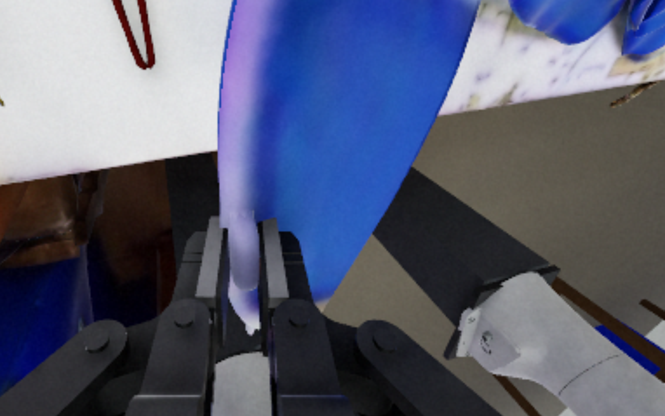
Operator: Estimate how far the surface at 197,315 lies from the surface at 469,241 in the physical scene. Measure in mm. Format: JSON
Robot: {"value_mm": 713}
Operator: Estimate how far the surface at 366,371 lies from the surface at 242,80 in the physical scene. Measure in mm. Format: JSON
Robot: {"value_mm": 72}
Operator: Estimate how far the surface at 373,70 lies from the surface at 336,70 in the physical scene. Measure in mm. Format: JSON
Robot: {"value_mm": 13}
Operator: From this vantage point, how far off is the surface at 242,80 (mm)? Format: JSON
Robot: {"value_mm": 77}
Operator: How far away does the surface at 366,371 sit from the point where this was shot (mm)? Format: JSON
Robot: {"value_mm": 78}
